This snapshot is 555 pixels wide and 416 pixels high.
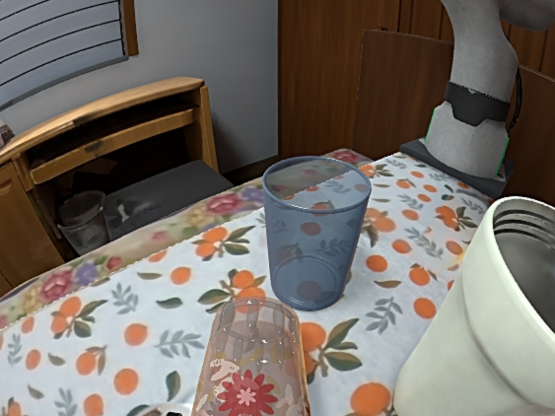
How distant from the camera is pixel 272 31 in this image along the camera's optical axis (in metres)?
1.588

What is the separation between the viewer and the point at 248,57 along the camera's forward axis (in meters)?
1.601

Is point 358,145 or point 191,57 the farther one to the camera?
point 191,57

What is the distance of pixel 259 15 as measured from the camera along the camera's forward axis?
4.827 ft

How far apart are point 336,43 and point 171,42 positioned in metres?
0.917

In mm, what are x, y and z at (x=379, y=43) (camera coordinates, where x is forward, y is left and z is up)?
(836, -368, 624)

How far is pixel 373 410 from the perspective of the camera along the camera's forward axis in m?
0.128

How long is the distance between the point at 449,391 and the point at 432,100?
946 mm

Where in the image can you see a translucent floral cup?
(243, 397)

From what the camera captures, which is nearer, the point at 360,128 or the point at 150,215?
the point at 150,215

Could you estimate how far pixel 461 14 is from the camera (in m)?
0.254

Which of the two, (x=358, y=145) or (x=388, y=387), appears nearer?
(x=388, y=387)

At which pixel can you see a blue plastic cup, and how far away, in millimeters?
(301, 198), 209 millimeters

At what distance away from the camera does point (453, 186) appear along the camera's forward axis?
0.353 metres

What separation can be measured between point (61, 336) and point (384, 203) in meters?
0.374

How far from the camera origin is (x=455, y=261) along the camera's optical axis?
0.754ft

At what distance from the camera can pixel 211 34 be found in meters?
1.369

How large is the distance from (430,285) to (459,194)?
203 millimetres

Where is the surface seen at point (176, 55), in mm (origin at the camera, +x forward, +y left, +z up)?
(1320, 582, 885)
